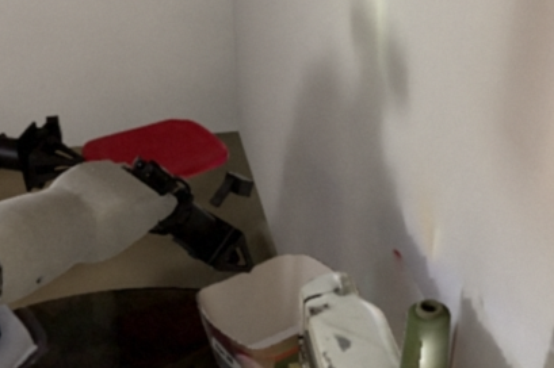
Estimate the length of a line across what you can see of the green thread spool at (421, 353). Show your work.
True size ~ 4.6 cm
Edges: (401, 352), (448, 355)
Apparent size = sqrt((448 - 401)**2 + (355 - 352)**2) = 47 px
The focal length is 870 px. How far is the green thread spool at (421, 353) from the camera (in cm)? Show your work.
Distance = focal length * true size / apparent size = 870 * 4.6 / 47 = 85.1 cm
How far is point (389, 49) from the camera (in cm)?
139.1
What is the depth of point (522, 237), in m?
0.979
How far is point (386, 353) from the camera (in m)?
0.954
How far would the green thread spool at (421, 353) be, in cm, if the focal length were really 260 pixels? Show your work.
Distance = focal length * true size / apparent size = 260 * 4.6 / 47 = 25.4 cm
